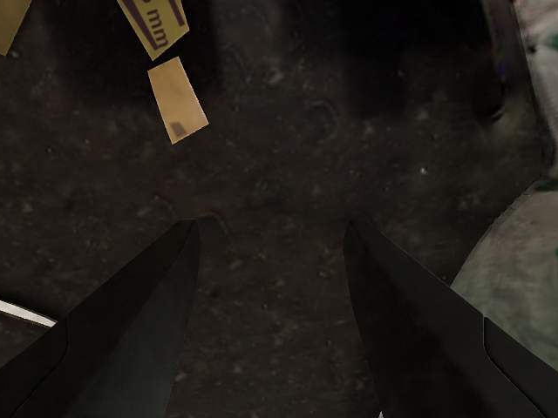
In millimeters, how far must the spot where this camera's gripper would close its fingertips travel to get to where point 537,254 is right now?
98

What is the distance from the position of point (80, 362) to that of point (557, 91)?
0.386 feet

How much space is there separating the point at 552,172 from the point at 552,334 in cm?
6.0

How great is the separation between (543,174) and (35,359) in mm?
126

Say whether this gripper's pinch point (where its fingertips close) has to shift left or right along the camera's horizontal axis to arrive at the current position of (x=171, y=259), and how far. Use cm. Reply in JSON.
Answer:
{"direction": "left", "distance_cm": 1.9}

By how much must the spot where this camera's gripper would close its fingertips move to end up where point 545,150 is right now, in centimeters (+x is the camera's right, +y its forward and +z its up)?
(7.6, 0.7, 2.3)

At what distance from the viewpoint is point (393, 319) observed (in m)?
0.053

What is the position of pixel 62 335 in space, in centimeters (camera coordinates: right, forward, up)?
(-3.1, 4.1, -1.8)

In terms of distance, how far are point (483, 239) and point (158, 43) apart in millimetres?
142

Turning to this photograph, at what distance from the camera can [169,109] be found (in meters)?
0.121

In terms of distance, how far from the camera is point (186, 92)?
0.393 feet

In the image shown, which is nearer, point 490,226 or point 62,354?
point 62,354

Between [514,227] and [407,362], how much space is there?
82mm

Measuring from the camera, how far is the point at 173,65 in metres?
0.118

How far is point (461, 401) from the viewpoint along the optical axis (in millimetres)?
38

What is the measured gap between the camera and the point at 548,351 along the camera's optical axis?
10.9cm

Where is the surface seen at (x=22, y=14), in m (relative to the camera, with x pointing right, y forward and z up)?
(-0.101, 0.113, 0.077)

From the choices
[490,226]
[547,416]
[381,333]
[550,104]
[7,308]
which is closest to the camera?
[547,416]

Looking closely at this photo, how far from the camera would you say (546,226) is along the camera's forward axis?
0.346 ft

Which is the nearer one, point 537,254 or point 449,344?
point 449,344

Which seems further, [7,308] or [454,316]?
[7,308]

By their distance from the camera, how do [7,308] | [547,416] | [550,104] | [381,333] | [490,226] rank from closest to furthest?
[547,416] < [381,333] < [550,104] < [490,226] < [7,308]

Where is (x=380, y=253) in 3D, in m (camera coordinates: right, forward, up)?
(0.020, 0.061, -0.009)

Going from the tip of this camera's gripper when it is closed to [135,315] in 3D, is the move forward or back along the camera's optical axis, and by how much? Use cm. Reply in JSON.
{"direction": "back", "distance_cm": 3.4}

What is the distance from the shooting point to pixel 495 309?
0.369ft

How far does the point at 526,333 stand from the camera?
0.111 meters
